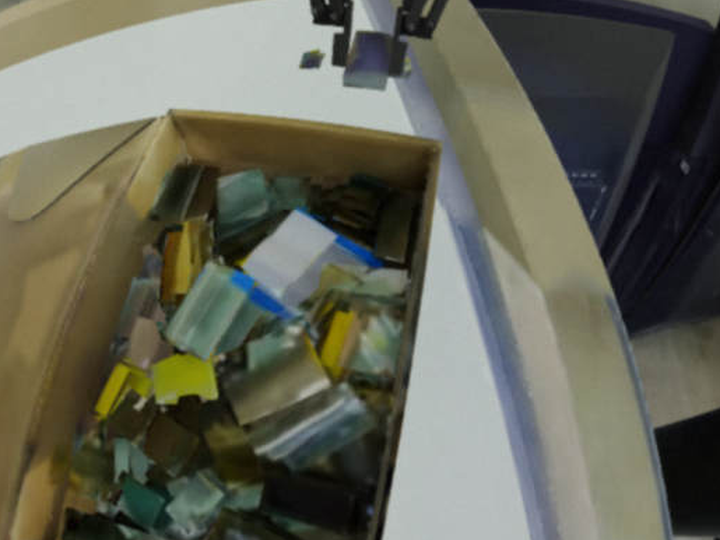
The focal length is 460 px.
what is distance of point column 593, row 52 to the camera
Tell me briefly.
26.2 inches, roughly.

what is distance of the purple rectangular block near column 366, row 58 to the camera
Tell me briefly.
9.7 inches, roughly.

what is distance of the brown cardboard box near column 41, row 323 to the camera
Tell me briefly.
6.7 inches, roughly.

what is distance of the yellow plastic chip near column 181, row 368 to the camera
Tell me briefly.
7.2 inches, roughly.

what is distance of point column 238, row 253 to the camera
Tell me briefly.
8.8 inches, roughly.

what is distance of point column 248, row 535 to the camera
Tell me briefly.
6.0 inches, roughly.

